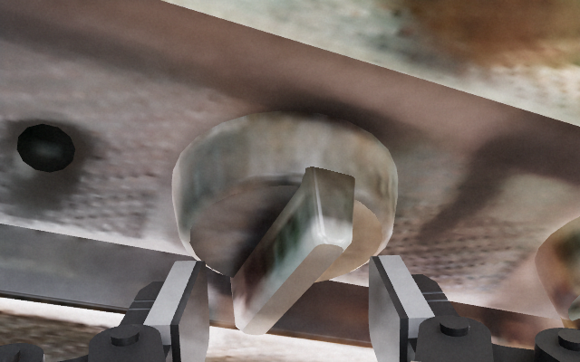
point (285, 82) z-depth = 14.9 centimetres
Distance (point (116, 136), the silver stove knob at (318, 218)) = 5.8 centimetres
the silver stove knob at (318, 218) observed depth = 14.3 centimetres
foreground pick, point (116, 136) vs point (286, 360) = point (116, 136)
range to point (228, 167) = 15.4 centimetres
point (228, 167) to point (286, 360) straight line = 11.1 centimetres
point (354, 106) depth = 15.6 centimetres
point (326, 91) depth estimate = 15.2 centimetres
